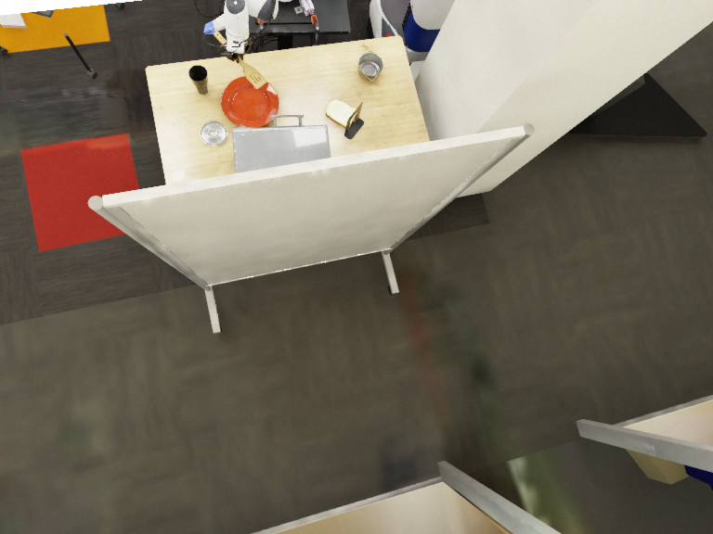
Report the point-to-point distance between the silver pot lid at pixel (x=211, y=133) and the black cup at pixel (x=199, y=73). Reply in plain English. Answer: Measured in 3D, the distance from the silver pot lid at pixel (x=211, y=133) to the black cup at pixel (x=199, y=73) is 0.26 metres.
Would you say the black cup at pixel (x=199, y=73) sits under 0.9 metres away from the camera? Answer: nope
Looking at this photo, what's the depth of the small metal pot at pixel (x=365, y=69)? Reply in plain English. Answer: The small metal pot at pixel (x=365, y=69) appears at a camera distance of 2.40 metres.
